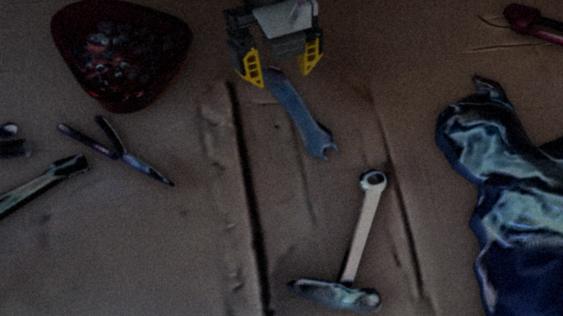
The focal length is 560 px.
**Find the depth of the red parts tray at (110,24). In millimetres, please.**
about 809 mm

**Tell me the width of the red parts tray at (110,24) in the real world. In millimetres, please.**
about 177 mm

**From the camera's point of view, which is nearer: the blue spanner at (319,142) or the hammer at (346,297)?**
the hammer

